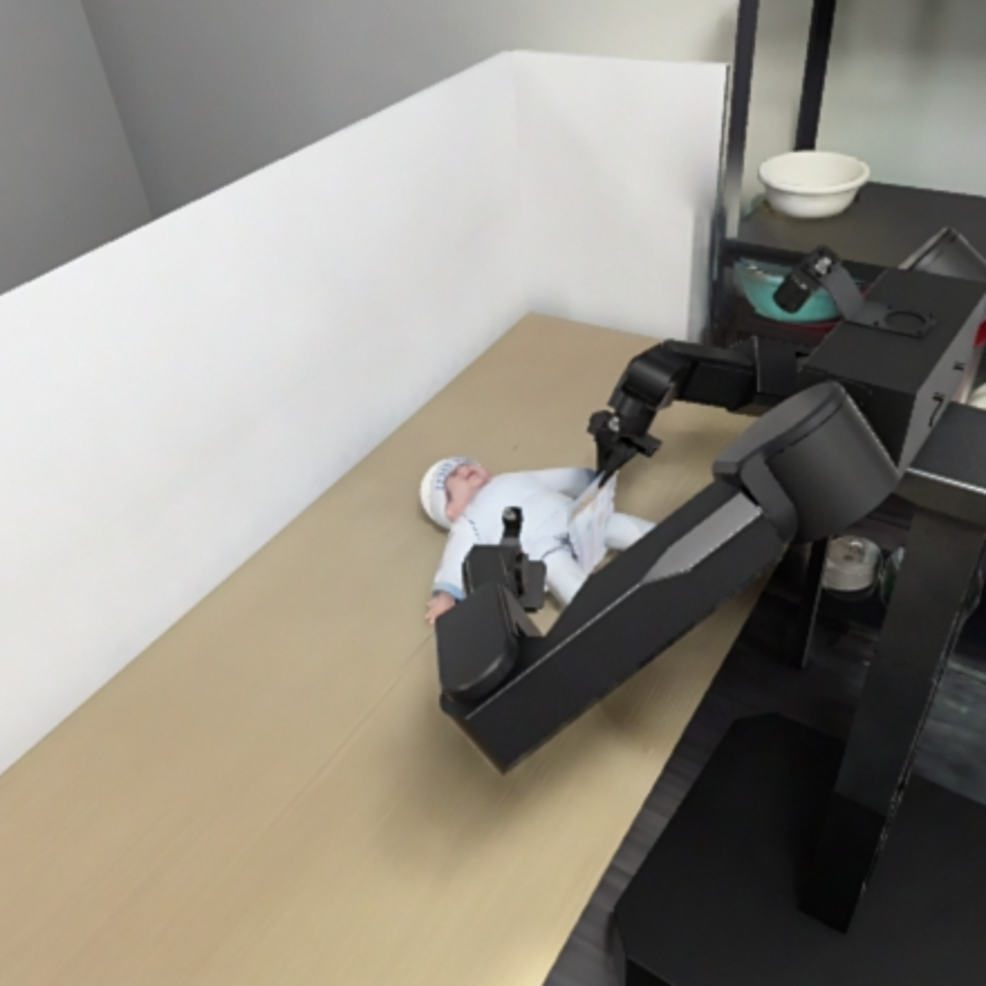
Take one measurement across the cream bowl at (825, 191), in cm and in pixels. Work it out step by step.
Physical size ≈ 18.9 cm
Edges: (764, 184), (862, 184)
Size in the image = 862 − 764 = 98 px
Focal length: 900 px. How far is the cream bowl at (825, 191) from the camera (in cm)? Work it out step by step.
Depth = focal length × physical size ÷ size in the image = 900 × 18.9 ÷ 98 = 173.6 cm
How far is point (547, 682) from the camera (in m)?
0.799
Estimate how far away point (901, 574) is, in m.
1.024
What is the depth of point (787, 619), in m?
2.363
